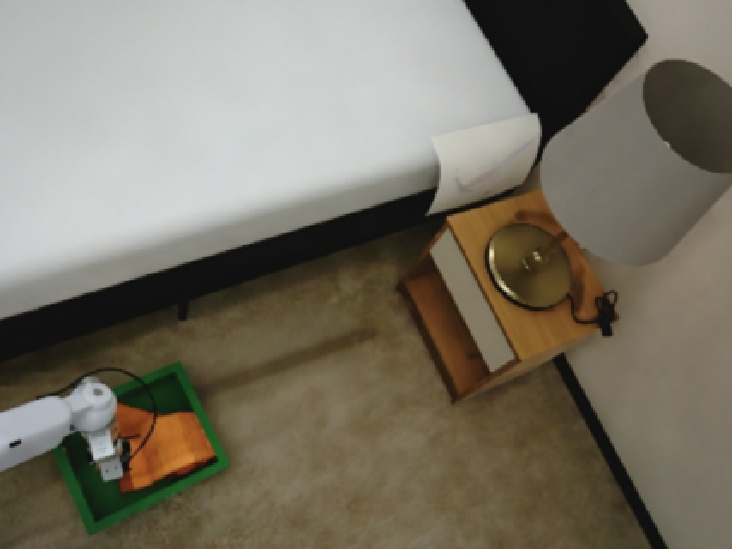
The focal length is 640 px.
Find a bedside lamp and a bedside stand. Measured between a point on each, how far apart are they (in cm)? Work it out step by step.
Bedside lamp: at (672, 132), depth ≈ 131.6 cm
Bedside stand: at (492, 347), depth ≈ 163.4 cm
Offset across the image ≈ 54.8 cm
Depth offset = 163.4 − 131.6 = 31.8 cm
Distance = √(offset across the image² + depth offset²) = √(54.8² + 31.8²) = 63.4 cm
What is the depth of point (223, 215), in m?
1.351
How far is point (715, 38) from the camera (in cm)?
132.6
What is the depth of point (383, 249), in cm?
205.2
